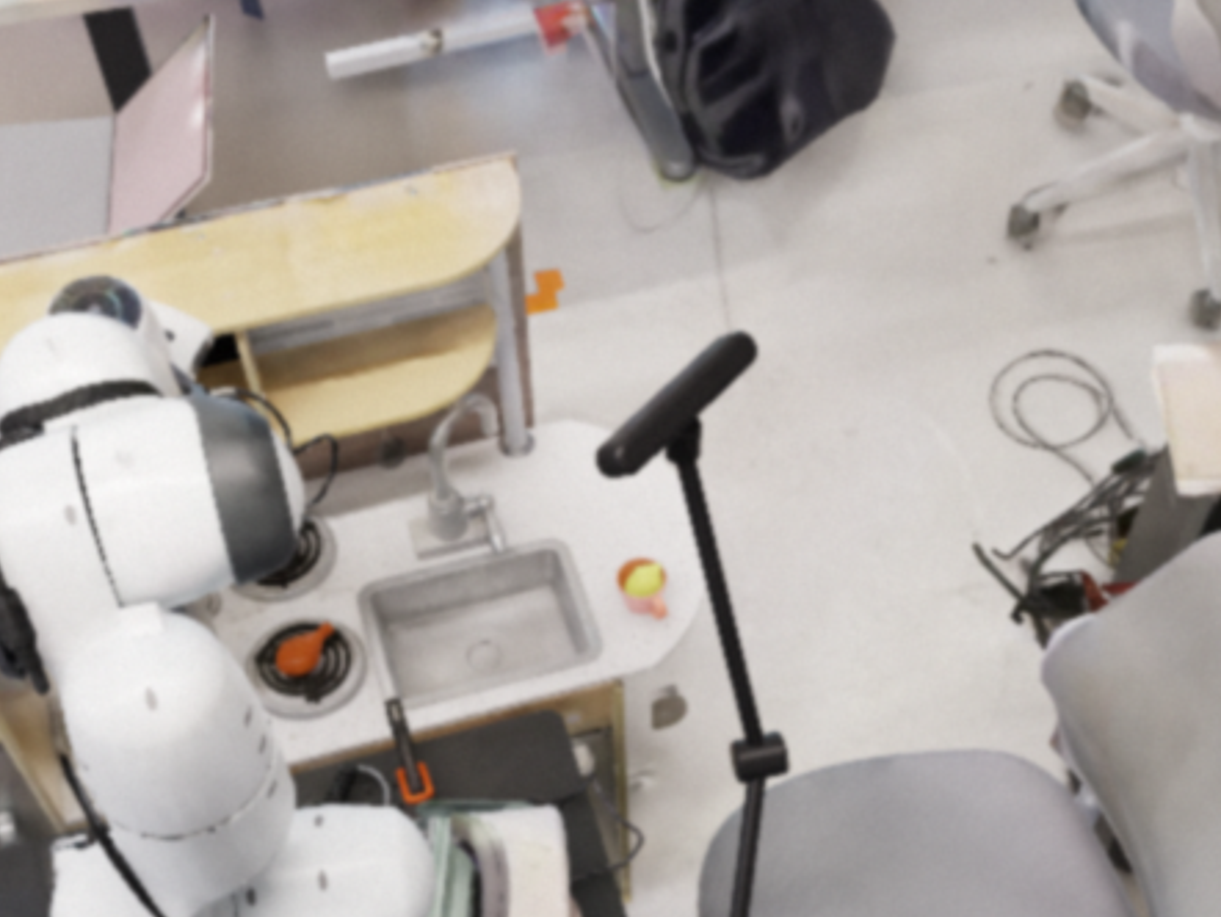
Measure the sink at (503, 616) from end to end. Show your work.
Physical size: about 25.2 cm
Endpoints: (370, 651), (585, 595)
Size in pixels = sqrt((585 - 370)^2 + (651 - 595)^2) = 222 px
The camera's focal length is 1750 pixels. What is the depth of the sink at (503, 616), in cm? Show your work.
Depth = focal length * physical size / size in pixels = 1750 * 25.2 / 222 = 198.6 cm
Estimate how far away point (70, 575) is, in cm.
93.2
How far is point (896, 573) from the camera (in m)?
2.745
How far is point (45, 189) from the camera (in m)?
2.145
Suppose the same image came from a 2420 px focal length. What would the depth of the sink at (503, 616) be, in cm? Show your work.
Depth = focal length * physical size / size in pixels = 2420 * 25.2 / 222 = 274.7 cm
